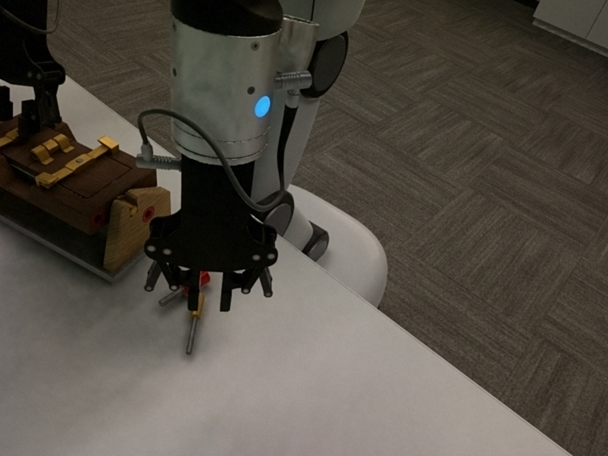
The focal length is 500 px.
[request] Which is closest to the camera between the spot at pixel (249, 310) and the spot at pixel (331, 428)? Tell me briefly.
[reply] That would be the spot at pixel (331, 428).
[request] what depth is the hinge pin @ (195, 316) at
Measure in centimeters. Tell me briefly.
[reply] 47.0 cm or so.
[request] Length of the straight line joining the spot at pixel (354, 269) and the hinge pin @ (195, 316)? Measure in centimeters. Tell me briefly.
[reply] It comes to 75.7 cm.
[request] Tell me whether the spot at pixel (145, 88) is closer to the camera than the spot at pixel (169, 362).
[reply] no
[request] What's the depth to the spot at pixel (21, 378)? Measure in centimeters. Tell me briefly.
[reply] Its depth is about 41.4 cm.
